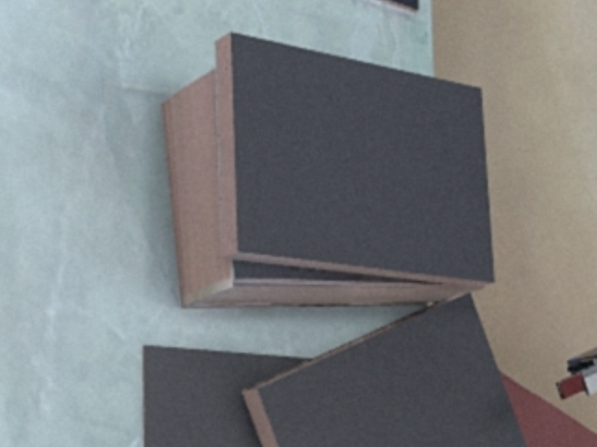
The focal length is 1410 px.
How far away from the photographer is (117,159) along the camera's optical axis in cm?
165.4

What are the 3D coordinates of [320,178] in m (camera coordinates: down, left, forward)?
(-0.051, -0.025, 1.610)

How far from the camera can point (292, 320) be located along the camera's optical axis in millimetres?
1753

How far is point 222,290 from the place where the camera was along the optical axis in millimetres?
1578

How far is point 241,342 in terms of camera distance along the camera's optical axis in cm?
170.0

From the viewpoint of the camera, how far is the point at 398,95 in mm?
1710

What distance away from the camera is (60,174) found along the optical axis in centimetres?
160.4

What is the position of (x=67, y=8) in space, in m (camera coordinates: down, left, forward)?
(-0.251, 0.270, 1.660)

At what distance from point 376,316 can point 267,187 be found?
344 millimetres

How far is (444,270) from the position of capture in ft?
5.550

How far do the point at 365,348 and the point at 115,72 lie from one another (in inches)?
17.92

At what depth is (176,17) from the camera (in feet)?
5.743

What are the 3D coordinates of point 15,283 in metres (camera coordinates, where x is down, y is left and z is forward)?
(0.066, 0.310, 1.541)

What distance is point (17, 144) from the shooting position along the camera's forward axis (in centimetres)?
158.1
